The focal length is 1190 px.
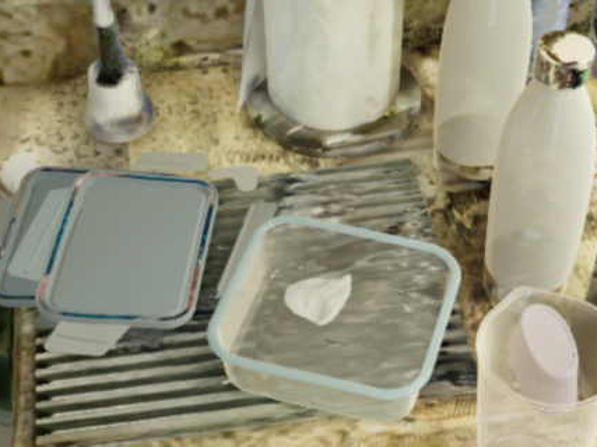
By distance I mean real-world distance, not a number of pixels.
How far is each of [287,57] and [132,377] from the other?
1.183 feet

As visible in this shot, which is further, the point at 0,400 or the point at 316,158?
the point at 316,158

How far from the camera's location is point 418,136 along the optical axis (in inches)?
48.97

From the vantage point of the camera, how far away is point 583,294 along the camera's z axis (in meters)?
1.091

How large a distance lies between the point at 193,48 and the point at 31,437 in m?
0.495

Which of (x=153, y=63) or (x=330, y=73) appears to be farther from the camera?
(x=153, y=63)

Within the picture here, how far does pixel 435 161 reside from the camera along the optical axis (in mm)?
1197

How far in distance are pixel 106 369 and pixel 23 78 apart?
1.364 ft

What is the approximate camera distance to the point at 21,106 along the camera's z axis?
4.214ft

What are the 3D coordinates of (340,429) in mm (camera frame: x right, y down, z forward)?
(35, 172, 993)

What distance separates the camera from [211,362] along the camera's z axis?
102.7cm

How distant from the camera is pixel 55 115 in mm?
1274

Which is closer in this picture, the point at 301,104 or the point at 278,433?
the point at 278,433

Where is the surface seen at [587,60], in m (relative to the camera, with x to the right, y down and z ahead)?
(0.216, -0.121, 0.886)

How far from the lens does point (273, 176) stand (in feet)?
3.889

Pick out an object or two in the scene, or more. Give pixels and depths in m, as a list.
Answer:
- bottle (545, 118): 0.917 m
- clear plastic cup (545, 384): 0.923 m
- dish brush (112, 57): 1.191 m
- clear food container (414, 306): 1.062 m
- container lid (161, 231): 1.115 m
- white paper towel roll (339, 67): 1.164 m

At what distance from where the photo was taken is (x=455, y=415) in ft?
3.284

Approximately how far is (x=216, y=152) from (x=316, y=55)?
15.6cm
